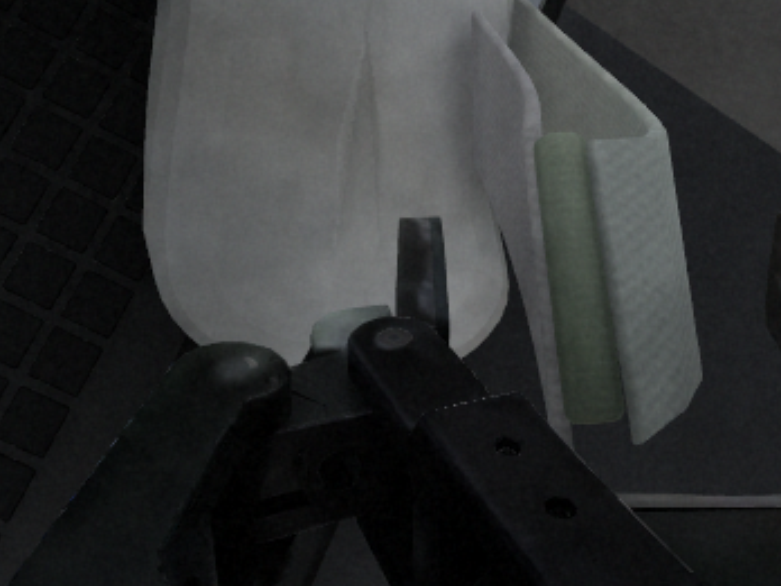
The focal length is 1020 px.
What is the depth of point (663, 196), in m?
0.161
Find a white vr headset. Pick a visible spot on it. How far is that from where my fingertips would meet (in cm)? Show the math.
Where the fingertips would meet: pixel (599, 260), depth ≈ 17.4 cm
White vr headset: pixel (331, 117), depth ≈ 25.3 cm
Ahead = object depth - fingertip depth = 25.3 - 17.4 = 7.9 cm
Right of the fingertips ≈ -5.1 cm
Down from the fingertips ≈ -2.7 cm
Distance = √(ahead² + right² + down²) = √(7.9² + (-5.1)² + (-2.7)²) = 9.8 cm
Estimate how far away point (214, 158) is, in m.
0.246
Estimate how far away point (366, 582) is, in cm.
43.2
